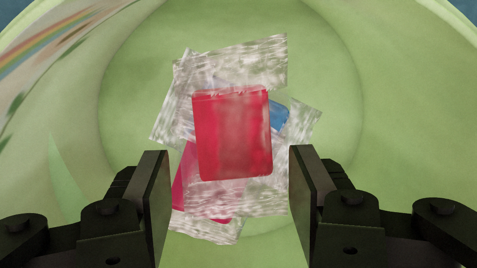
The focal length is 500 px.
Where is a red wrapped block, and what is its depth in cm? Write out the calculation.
Location: (237, 94)
Opposite edges: (229, 46), (240, 217)
Size in pixels = sqrt((240 - 229)^2 + (217 - 46)^2) = 171 px
Real size ≈ 7.0 cm
Distance = focal length * real size / size in pixels = 500 * 7.0 / 171 = 20.5 cm
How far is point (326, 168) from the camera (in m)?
0.145
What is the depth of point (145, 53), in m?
0.212
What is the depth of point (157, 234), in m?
0.131
